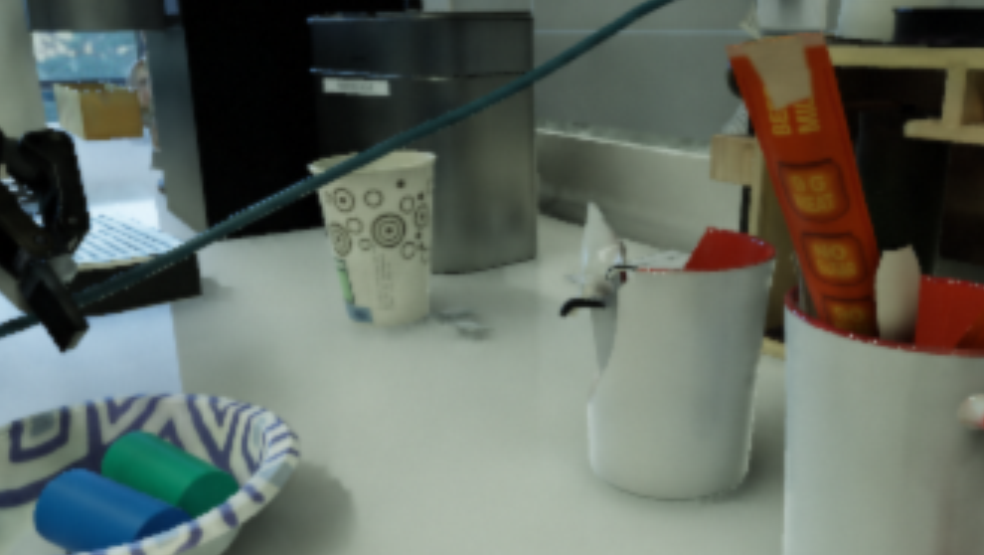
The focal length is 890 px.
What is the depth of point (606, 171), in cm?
90.3
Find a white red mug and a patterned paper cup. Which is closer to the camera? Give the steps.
White red mug: at (657, 416), depth ~ 38.6 cm
Patterned paper cup: at (368, 261), depth ~ 61.4 cm
Compare the depths: 38.6 < 61.4
Closer to the camera: white red mug
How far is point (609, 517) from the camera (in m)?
0.389
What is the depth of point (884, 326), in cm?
26.5
